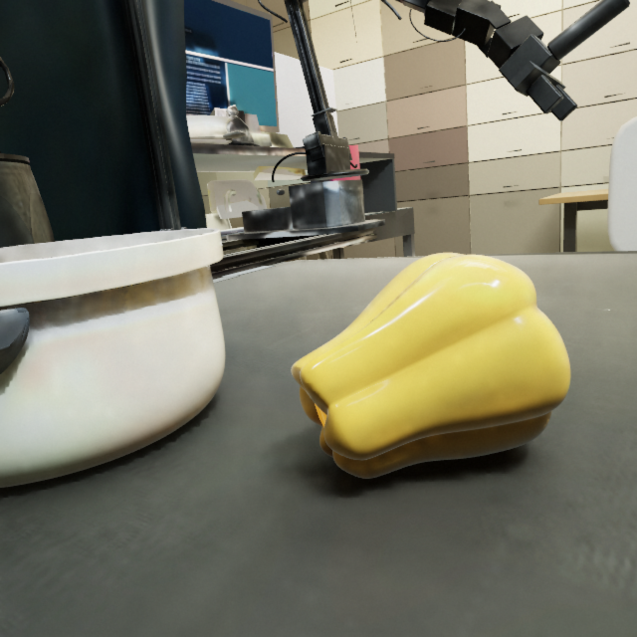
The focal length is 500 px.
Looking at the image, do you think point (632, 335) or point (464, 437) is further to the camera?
point (632, 335)

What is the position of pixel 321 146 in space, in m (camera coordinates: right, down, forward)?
(0.005, -0.236, 0.694)

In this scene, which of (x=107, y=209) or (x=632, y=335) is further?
(x=107, y=209)

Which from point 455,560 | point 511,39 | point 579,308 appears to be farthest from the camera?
point 511,39

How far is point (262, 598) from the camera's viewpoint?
0.087 metres

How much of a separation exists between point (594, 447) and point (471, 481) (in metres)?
0.035

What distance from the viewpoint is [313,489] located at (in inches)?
4.64

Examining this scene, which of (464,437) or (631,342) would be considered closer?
(464,437)

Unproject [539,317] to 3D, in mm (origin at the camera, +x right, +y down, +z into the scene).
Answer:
(47, 0, 107)

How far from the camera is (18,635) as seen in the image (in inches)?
3.30

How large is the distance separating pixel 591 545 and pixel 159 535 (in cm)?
8.4

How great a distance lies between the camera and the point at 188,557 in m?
0.099

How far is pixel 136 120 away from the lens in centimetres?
67.2

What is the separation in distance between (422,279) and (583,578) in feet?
0.213

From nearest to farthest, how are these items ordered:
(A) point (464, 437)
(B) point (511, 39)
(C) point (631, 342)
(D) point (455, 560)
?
(D) point (455, 560) < (A) point (464, 437) < (C) point (631, 342) < (B) point (511, 39)

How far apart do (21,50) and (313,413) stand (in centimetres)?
59.8

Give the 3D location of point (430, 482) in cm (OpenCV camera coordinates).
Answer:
(2.6, 3.8, 11.6)

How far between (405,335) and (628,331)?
0.149 m

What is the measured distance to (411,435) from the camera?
107 millimetres

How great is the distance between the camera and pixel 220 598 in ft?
0.287

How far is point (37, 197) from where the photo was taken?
14.26 inches

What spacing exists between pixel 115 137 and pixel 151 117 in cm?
5.2

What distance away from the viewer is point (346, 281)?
40.9 cm
